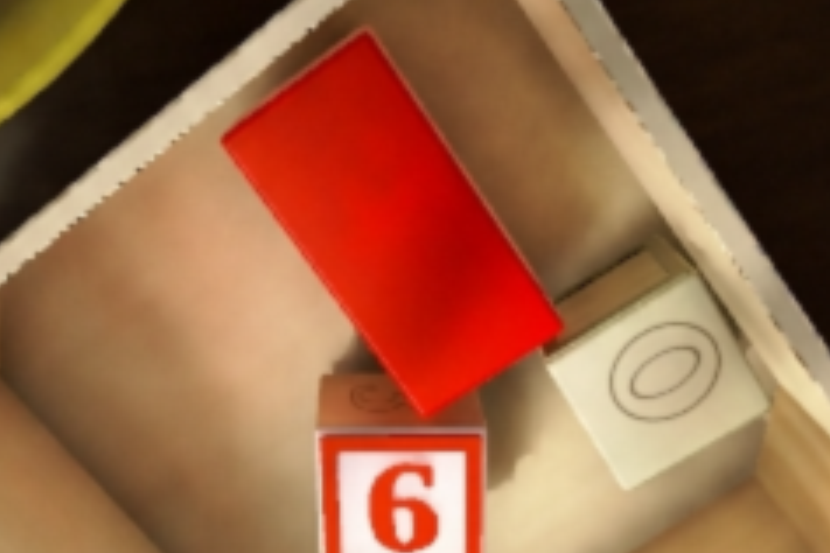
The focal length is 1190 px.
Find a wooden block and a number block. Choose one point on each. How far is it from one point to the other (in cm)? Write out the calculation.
Wooden block: at (611, 351), depth ≈ 20.3 cm
Number block: at (365, 442), depth ≈ 20.8 cm
Offset across the image ≈ 4.5 cm
Depth offset = 20.8 − 20.3 = 0.5 cm
Total distance = √(offset across the image² + depth offset²) = √(4.5² + 0.5²) = 4.5 cm
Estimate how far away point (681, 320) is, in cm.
20.1
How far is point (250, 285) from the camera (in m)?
0.230
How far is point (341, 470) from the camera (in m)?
0.213
